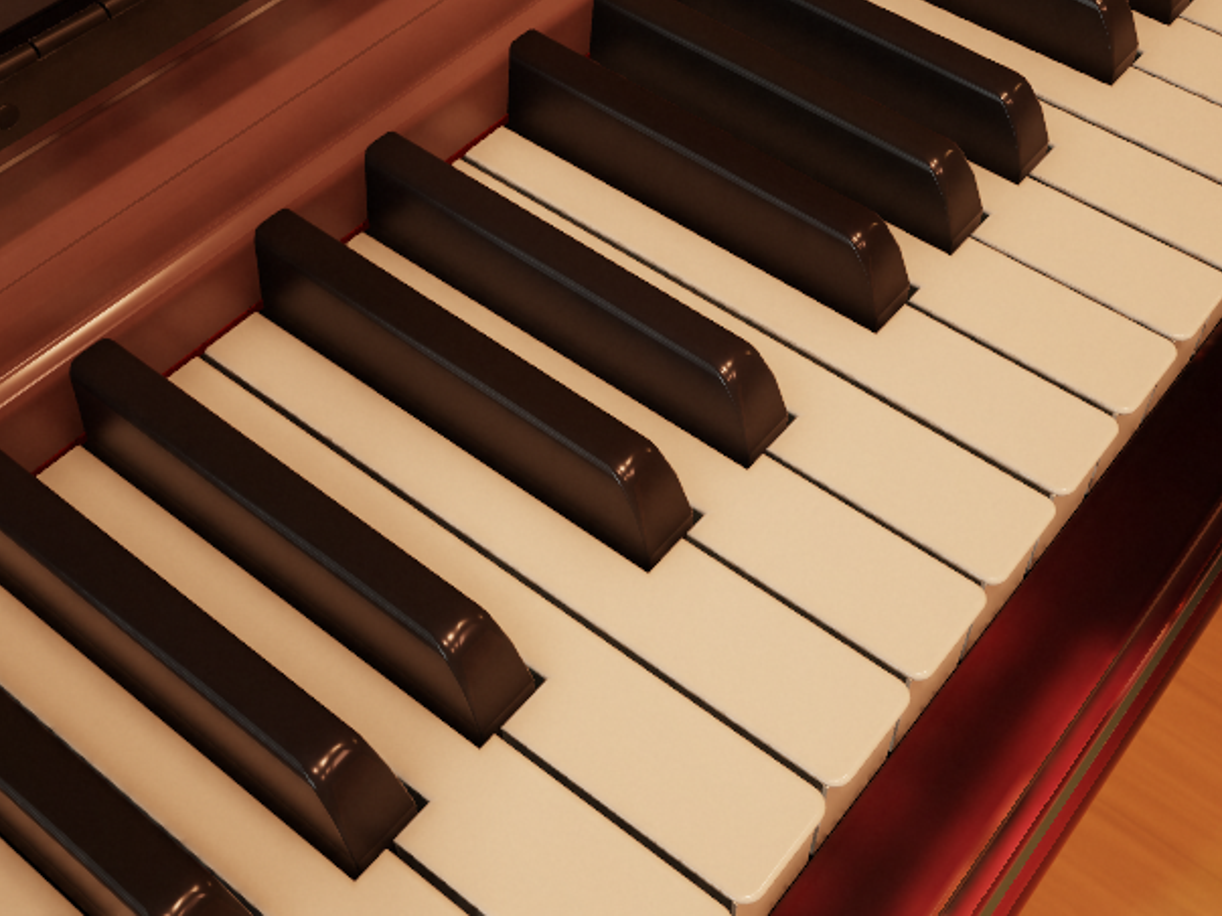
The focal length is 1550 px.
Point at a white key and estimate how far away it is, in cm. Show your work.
Location: (1048, 221)
Opposite edges: (974, 229), (1191, 352)
Apparent span = √((1191 - 974)² + (352 - 229)²) = 249 px
Physical span ≈ 5.0 cm
Depth = focal length × physical span / apparent span = 1550 × 5.0 / 249 = 31.1 cm
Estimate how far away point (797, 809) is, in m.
0.231
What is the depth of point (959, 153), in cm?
30.3
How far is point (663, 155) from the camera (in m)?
0.304
